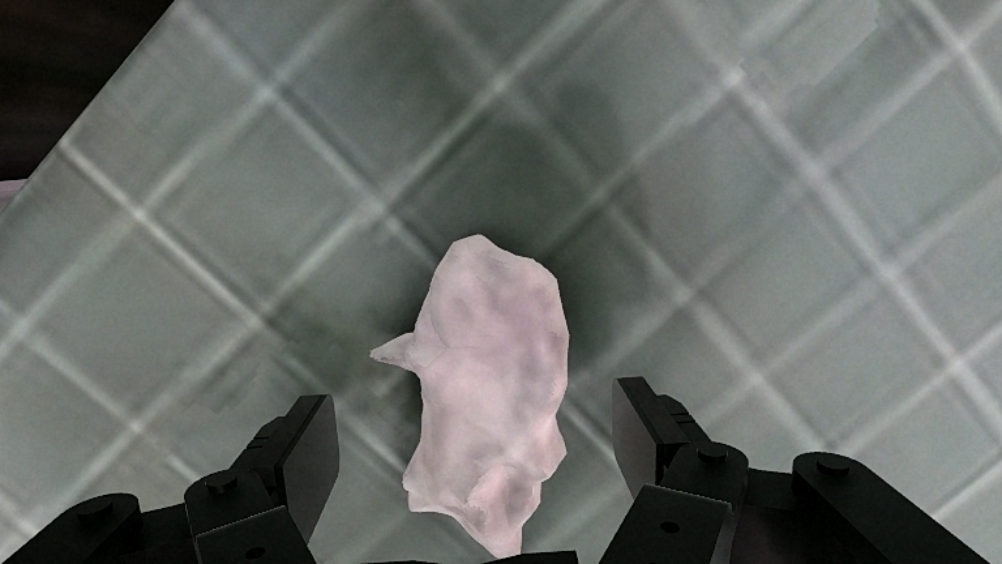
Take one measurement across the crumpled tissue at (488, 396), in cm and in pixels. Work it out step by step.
True size ≈ 5.1 cm
Opposite edges: (379, 346), (558, 428)
Apparent size = √((558 - 379)² + (428 - 346)²) = 197 px
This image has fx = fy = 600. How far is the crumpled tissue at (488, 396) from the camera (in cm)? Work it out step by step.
Depth = focal length · true size / apparent size = 600 · 5.1 / 197 = 15.5 cm
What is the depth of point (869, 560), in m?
0.083
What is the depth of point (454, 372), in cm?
14.8
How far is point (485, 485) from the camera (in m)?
0.150
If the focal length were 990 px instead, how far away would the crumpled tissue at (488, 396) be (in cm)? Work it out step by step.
Depth = focal length · true size / apparent size = 990 · 5.1 / 197 = 25.6 cm
